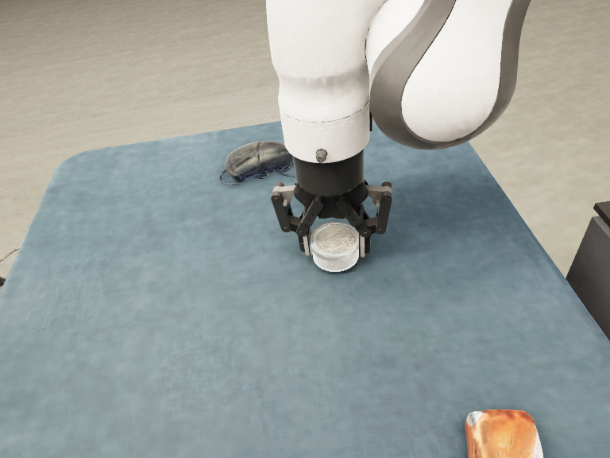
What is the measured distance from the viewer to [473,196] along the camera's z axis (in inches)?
26.78

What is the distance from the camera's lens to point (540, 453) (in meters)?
0.404

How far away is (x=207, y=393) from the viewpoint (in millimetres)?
497

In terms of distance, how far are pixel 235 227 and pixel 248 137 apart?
237 millimetres

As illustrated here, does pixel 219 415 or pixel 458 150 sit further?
pixel 458 150

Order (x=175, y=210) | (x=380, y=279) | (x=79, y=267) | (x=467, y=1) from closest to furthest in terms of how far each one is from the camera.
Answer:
(x=467, y=1) → (x=380, y=279) → (x=79, y=267) → (x=175, y=210)

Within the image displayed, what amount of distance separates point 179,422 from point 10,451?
0.174 meters

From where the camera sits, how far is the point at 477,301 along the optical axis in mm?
550

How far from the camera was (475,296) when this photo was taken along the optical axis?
55.6cm

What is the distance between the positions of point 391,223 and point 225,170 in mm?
284

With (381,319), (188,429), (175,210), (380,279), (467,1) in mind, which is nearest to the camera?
(467,1)

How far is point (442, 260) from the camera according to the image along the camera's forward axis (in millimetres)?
600

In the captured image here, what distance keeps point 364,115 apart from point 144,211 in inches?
16.59

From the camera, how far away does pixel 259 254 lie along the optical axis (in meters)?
0.637

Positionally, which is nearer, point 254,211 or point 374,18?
point 374,18

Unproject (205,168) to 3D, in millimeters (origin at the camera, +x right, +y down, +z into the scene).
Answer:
(-169, -103, 797)

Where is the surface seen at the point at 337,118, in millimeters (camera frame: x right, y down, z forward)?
(29, -100, 428)

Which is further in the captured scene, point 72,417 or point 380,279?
point 380,279

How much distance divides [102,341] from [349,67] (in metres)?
0.418

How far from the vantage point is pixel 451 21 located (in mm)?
299

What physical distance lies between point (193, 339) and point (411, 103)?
36.9cm

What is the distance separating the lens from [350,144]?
0.453 m

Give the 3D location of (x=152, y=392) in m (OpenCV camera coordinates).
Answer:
(-0.163, 0.175, 0.503)
